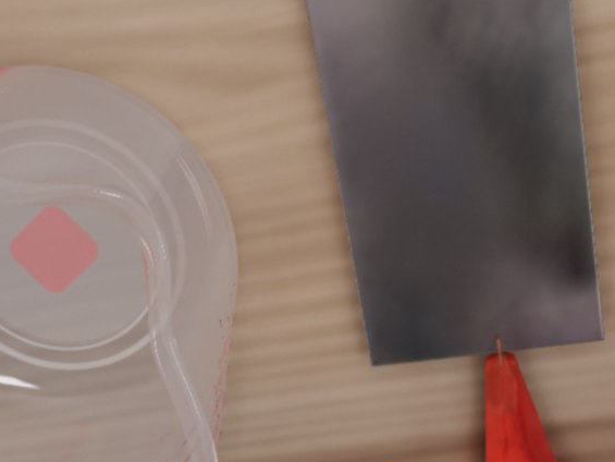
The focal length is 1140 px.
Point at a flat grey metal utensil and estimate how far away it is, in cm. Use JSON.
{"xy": [407, 101], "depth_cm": 20.0}
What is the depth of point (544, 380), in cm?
22.0
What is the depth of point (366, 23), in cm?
19.6
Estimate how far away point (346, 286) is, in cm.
21.9
